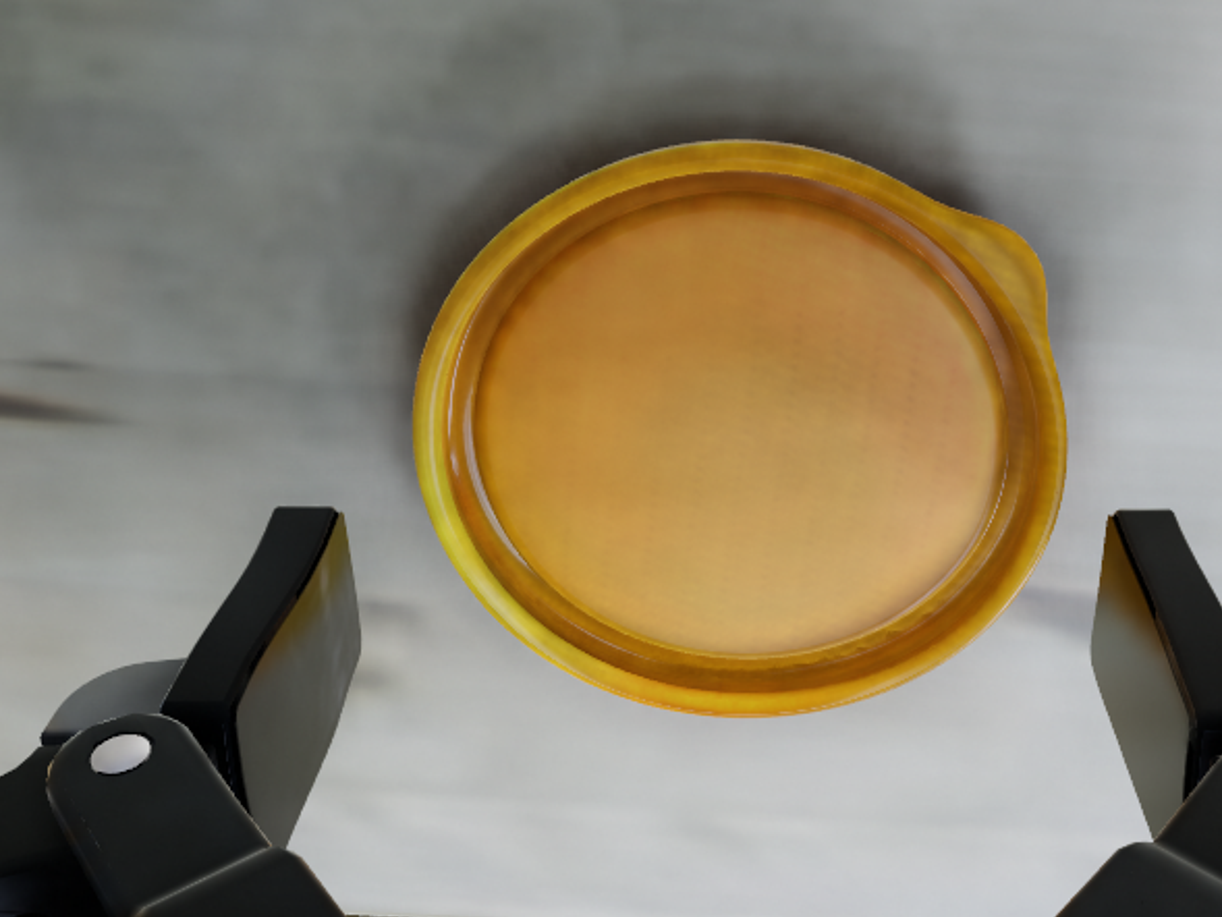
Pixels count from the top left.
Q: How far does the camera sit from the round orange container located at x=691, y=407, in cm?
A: 17.9 centimeters
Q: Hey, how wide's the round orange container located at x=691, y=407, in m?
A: 0.079 meters
